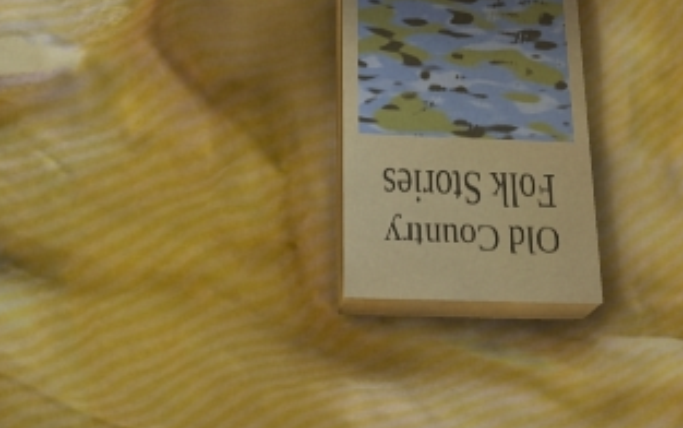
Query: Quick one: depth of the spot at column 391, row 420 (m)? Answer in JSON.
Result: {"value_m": 0.499}
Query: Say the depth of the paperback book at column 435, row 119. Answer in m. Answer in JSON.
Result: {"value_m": 0.542}
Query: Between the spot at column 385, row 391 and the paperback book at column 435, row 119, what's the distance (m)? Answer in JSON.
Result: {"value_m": 0.127}
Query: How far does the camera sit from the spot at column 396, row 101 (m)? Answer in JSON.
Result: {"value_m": 0.543}
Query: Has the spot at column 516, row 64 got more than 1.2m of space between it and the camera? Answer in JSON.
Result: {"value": false}
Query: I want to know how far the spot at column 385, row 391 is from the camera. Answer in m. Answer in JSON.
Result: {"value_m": 0.509}
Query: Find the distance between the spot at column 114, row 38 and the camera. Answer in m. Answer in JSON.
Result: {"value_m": 0.563}
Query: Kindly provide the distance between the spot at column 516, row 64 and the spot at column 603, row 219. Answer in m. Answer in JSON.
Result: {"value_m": 0.085}
